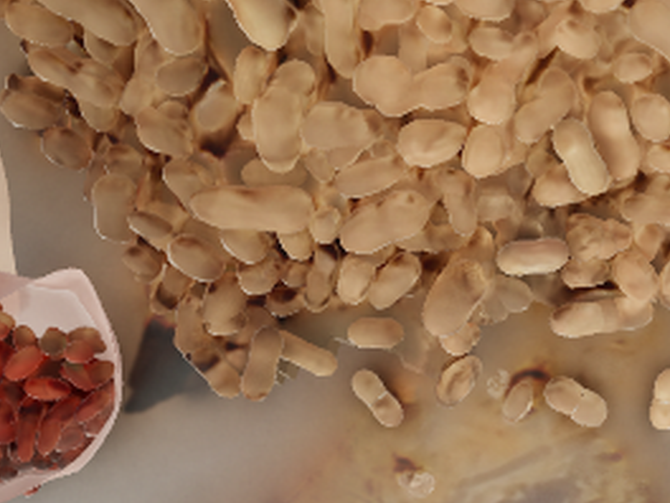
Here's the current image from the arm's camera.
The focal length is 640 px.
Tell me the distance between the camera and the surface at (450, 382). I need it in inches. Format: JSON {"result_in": 10.0}
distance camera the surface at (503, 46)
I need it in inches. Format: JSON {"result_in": 8.4}
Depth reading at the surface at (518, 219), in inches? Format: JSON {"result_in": 9.9}
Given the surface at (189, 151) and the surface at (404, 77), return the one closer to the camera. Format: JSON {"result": "surface at (404, 77)"}
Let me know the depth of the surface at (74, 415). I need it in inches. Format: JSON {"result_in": 10.7}
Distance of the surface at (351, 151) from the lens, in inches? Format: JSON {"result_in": 9.1}
